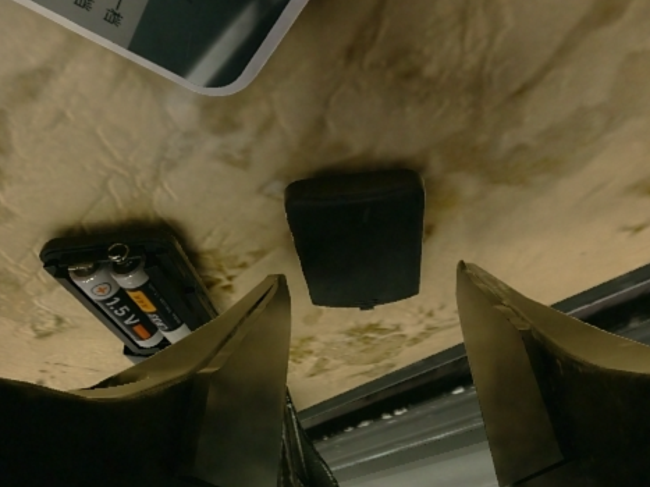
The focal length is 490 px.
(1) Say which is nearer to the lens: point 302,280 or point 290,182.
Solution: point 290,182
(2) Which object, point 52,290 or point 235,405, has more distance to the camera?
Solution: point 52,290
(3) Range to the battery at 152,297? Answer in inches. Just the number.
Solution: 5.8
(4) Could you figure out which of point 595,398 and point 46,78 is farther away?
Solution: point 46,78
(5) Work out how far point 327,388 is from the camera's viewpoint. Answer in inches. Just the number.
Solution: 9.9
